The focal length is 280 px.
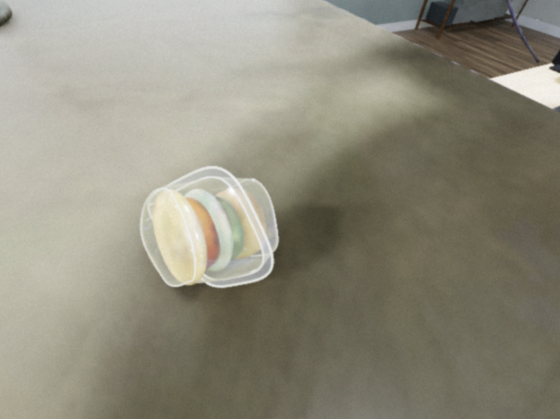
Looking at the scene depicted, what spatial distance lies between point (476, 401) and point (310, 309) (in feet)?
0.161

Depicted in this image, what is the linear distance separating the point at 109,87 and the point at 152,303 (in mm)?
159

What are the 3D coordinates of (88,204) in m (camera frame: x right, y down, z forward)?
(-0.079, -0.002, 0.117)

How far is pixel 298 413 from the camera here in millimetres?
73

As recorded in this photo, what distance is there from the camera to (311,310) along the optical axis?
0.298ft

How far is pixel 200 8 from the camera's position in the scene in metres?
0.301

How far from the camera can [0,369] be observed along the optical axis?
78 mm

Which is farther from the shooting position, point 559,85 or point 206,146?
point 559,85

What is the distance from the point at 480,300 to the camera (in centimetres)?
9.4

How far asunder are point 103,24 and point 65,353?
29.6 centimetres

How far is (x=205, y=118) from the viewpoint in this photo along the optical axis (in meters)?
0.162

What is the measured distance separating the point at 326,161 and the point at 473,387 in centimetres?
10.0

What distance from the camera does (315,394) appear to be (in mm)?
76

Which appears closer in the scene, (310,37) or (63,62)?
(63,62)

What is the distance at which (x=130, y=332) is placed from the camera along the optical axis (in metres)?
0.085

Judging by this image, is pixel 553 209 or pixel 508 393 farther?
pixel 553 209

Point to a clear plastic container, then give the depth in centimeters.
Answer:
(237, 230), 7.3 centimeters

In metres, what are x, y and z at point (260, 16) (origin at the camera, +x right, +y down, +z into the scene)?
(-0.020, -0.202, 0.290)
